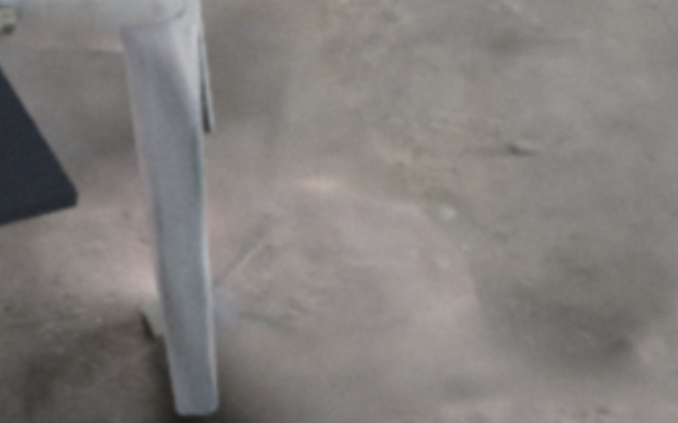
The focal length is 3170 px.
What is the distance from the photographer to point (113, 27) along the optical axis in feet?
7.543

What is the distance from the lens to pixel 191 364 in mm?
2521

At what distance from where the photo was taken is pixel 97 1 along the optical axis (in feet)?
7.493

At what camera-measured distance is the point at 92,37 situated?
7.559 feet

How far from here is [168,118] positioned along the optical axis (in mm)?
2355

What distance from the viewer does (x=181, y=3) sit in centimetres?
231.4
